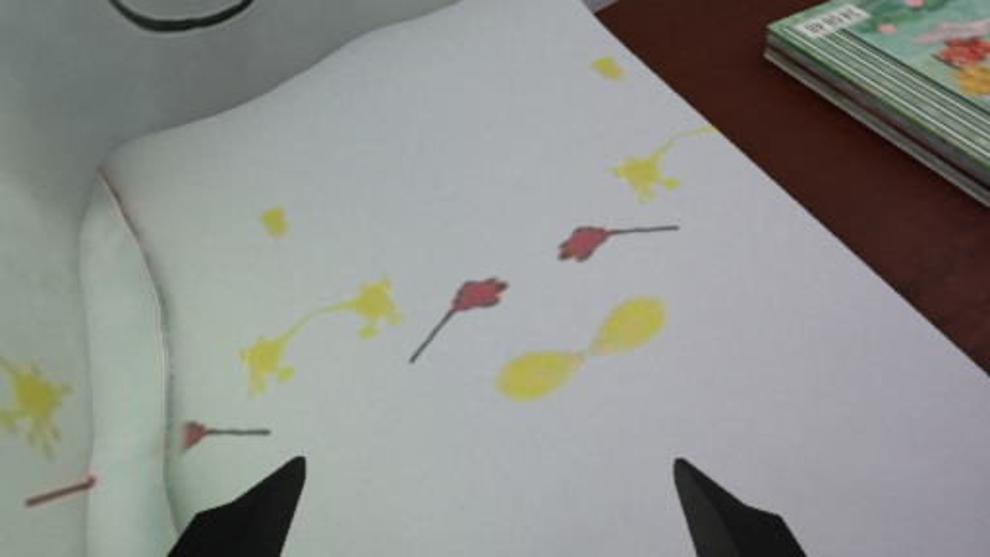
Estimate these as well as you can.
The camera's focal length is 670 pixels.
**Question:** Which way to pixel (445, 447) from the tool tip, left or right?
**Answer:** Confirmed: left.

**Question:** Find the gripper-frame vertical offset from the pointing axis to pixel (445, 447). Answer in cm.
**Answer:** The gripper's vertical error to pixel (445, 447), expressed in its own frame, is 8.0 cm down.

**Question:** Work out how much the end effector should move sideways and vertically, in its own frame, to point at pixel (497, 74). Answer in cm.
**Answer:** Move the gripper 0.4 cm right and 9.1 cm up.

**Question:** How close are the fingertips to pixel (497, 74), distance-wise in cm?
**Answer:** 36.3 cm, roughly.

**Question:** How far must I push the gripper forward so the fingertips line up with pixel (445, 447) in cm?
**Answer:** Around 12.7 cm forward.

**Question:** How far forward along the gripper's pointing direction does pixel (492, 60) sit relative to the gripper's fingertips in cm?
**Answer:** Still 36.3 cm.

